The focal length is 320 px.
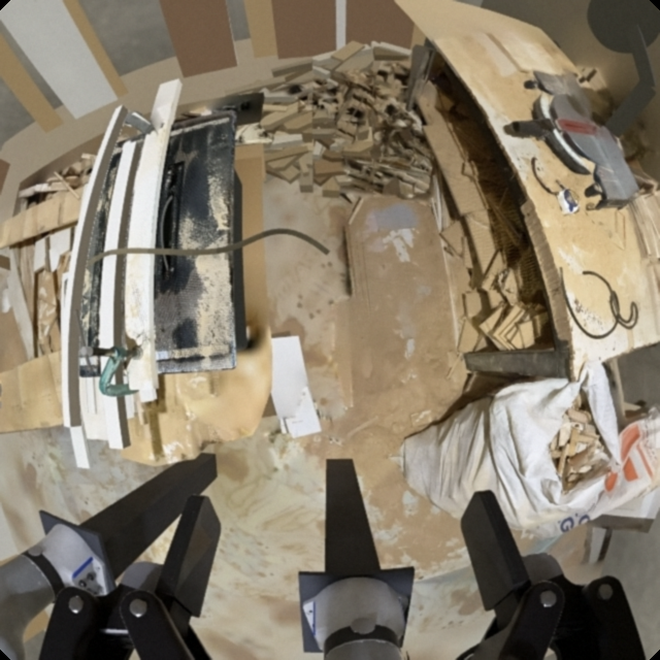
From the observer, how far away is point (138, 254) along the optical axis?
1.487ft

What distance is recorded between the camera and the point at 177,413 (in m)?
0.677

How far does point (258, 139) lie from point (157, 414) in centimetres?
88.1

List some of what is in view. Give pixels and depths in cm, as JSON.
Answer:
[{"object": "long white strip", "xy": [68, 402], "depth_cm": 38.5}, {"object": "long white board", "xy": [165, 100], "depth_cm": 48.7}]

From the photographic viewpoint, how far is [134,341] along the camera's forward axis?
44.0 centimetres

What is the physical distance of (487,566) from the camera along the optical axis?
0.223 ft

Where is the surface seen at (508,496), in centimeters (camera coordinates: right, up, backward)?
(54.8, -51.1, -77.0)

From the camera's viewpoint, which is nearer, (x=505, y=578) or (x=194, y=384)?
(x=505, y=578)

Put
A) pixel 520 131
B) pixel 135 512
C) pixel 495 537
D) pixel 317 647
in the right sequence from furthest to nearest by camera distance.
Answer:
pixel 135 512
pixel 520 131
pixel 317 647
pixel 495 537

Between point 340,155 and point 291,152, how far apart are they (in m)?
0.217

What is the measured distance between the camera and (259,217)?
2.362ft

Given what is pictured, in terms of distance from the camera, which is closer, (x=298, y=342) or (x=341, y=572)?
(x=341, y=572)

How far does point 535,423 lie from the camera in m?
0.695

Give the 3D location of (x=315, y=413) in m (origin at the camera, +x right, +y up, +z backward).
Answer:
(-0.047, -0.259, -0.963)

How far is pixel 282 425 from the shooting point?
95.7cm

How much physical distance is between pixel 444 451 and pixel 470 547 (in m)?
1.100

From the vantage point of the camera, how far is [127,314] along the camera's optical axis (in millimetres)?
444

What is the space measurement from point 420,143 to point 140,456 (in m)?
1.652
